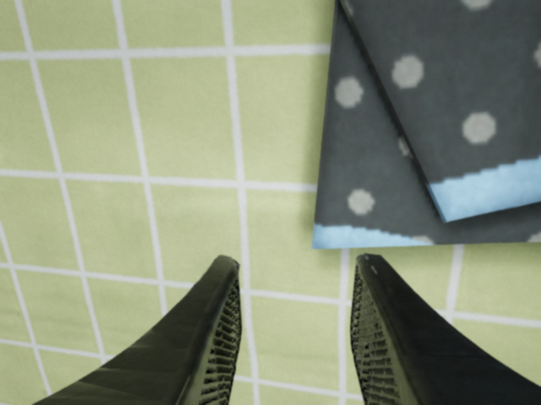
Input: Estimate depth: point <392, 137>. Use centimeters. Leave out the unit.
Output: 14.6
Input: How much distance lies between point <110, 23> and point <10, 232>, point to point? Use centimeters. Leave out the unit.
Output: 11.1
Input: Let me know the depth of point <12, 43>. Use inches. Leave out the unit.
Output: 7.0
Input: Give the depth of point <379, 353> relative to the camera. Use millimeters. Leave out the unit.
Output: 92
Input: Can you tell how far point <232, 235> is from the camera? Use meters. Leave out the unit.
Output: 0.187
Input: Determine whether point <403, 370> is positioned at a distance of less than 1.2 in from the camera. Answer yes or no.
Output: no
